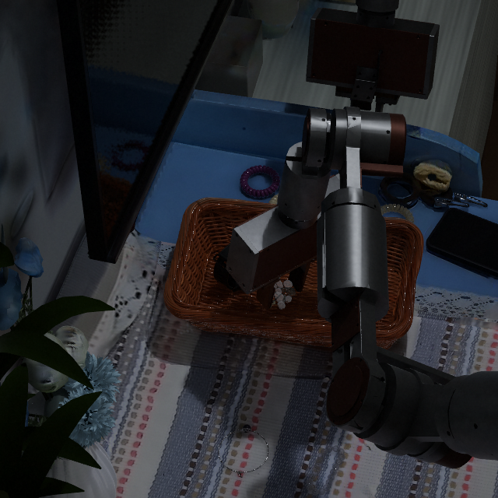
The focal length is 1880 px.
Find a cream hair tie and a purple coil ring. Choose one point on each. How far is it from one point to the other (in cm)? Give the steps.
Cream hair tie: at (433, 168), depth ≈ 241.9 cm
Purple coil ring: at (242, 183), depth ≈ 243.9 cm
Difference across the image ≈ 24.7 cm
Depth difference = 243.9 − 241.9 = 2.0 cm
Straight-line distance = √(difference across the image² + depth difference²) = √(24.7² + 2.0²) = 24.8 cm
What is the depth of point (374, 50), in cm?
227.5
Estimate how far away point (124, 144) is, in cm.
212.1
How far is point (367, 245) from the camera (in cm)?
190.5
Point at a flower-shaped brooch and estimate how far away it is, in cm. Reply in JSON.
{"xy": [281, 297], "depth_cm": 226.8}
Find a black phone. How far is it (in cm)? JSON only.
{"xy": [469, 236], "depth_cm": 236.7}
